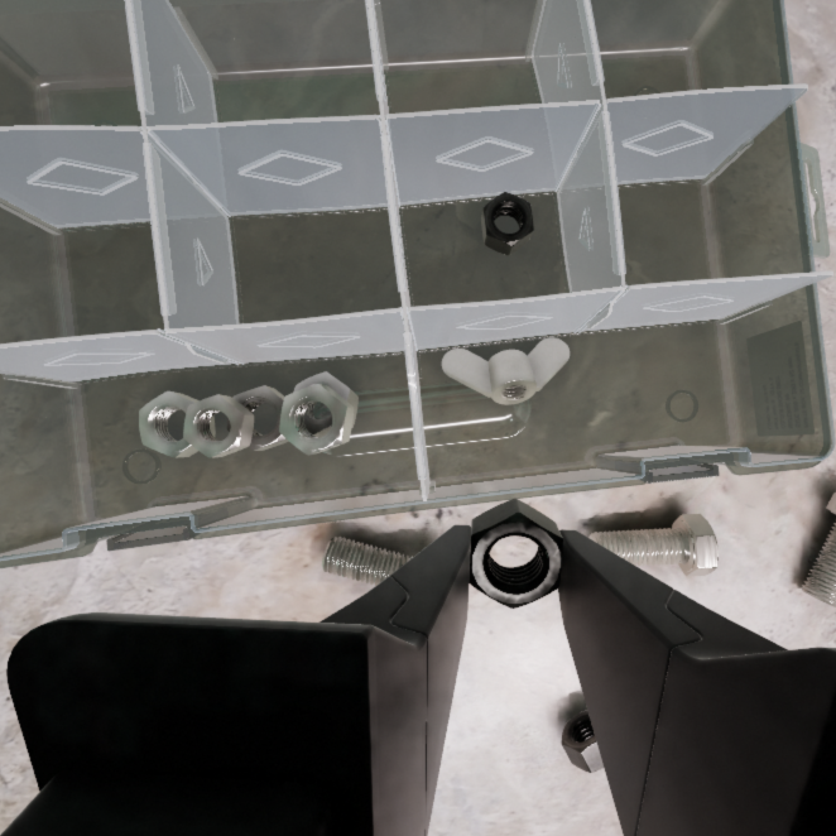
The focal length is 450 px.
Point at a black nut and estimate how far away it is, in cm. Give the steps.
Position in the image: (513, 519)
Edge pixels: (516, 498), (516, 607)
Size in pixels = 607 - 498 = 109 px
Physical size ≈ 2.4 cm
Distance = focal length * physical size / size in pixels = 450 * 2.4 / 109 = 9.9 cm
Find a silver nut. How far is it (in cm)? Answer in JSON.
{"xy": [154, 438], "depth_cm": 17.9}
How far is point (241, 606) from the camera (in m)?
0.196
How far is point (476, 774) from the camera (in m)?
0.202
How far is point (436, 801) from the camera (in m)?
0.201
